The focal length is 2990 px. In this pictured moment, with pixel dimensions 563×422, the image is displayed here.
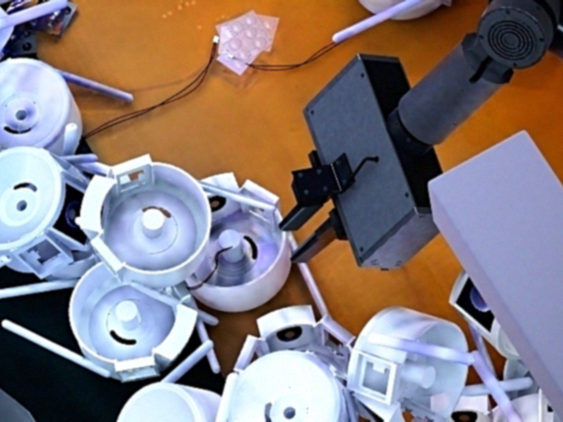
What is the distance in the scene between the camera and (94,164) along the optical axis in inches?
102.08

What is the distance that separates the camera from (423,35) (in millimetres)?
2665

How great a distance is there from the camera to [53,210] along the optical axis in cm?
250.7

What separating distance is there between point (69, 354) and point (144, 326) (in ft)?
0.224

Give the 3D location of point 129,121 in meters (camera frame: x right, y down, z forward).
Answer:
(-0.136, -0.080, 2.662)

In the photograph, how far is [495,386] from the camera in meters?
2.406

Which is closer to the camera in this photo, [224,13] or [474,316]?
[474,316]

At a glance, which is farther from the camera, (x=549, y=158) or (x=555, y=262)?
(x=549, y=158)

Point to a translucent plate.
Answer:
(245,46)

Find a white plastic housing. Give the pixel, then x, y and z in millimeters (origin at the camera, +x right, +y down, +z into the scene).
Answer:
[398, 9], at (103, -178, 2629)

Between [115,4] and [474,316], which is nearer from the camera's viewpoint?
[474,316]

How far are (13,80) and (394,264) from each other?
44.3cm

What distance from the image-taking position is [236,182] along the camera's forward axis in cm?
256.7

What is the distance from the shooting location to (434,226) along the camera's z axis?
7.719 ft

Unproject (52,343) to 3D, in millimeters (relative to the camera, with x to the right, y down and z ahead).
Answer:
(-195, 113, 2538)

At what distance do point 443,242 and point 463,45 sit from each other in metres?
0.326

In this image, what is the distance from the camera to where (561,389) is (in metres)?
1.250

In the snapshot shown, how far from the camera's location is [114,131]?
2660 mm

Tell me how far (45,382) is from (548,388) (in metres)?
1.338
